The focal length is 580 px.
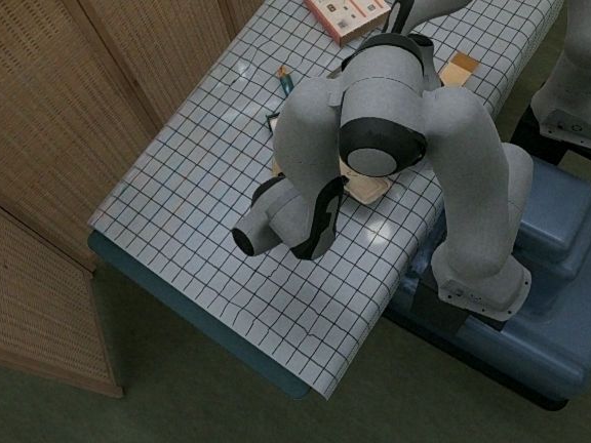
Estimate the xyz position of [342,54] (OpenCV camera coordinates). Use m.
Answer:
(0.129, -0.461, 1.595)

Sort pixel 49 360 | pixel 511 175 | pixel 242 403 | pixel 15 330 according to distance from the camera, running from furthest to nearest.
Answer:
pixel 242 403 > pixel 49 360 > pixel 15 330 > pixel 511 175

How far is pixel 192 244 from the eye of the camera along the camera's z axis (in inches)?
56.37

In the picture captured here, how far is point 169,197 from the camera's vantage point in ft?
4.89

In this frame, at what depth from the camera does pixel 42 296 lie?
1.73 metres

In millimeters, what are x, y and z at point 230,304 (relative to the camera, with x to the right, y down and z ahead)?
(-152, 194, 1363)

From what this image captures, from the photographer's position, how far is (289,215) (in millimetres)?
1104

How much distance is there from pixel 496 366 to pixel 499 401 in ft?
0.73

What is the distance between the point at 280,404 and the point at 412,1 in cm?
140.7

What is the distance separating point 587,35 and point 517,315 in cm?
82.9

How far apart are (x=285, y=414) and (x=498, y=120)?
1392 millimetres

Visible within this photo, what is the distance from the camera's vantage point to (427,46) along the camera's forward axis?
1166 mm

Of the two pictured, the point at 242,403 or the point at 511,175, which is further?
the point at 242,403

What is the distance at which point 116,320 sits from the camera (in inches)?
84.64

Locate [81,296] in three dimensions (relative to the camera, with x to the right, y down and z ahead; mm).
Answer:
(-743, 262, 2041)

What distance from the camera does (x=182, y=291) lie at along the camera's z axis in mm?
1388

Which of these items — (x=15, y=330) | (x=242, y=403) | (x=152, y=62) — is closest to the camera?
(x=15, y=330)

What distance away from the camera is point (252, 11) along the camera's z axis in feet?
7.53

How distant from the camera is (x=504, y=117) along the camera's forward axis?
228.6cm

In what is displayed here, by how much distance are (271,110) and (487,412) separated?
120.6 centimetres

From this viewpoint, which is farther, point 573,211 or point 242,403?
point 242,403

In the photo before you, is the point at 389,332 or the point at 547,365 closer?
the point at 547,365

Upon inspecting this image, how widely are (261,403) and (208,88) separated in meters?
1.06
